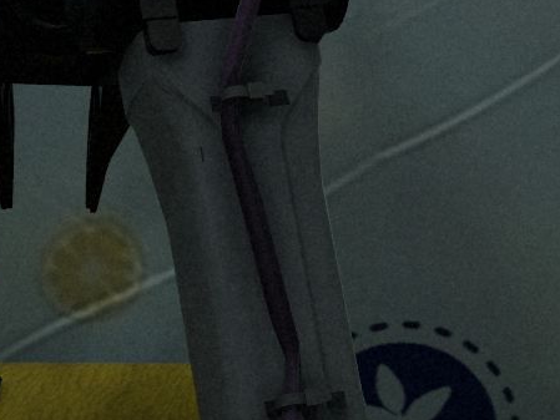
Answer this for the image: the spot at pixel [185, 400] closer to the camera than the spot at pixel [289, 130]? no
I'd like the distance from the camera to the spot at pixel [253, 91]. Roughly 0.682 meters from the viewpoint.
What distance separates the spot at pixel [281, 406] from the camera? The depth is 0.654 meters.
Can you measure the spot at pixel [185, 400] to the spot at pixel [253, 91]? The distance is about 0.438 meters.
Where along the depth axis is the spot at pixel [170, 5], counting from the camera? Depth: 0.687 meters.
